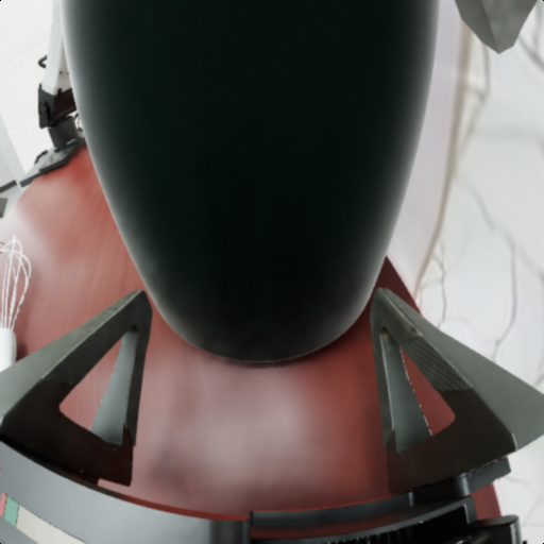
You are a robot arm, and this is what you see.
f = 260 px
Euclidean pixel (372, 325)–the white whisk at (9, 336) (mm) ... 241
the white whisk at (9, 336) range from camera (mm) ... 124
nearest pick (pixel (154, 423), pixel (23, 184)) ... pixel (154, 423)
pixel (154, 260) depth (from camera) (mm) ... 91
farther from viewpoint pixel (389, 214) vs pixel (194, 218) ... pixel (389, 214)
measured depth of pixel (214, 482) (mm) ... 101
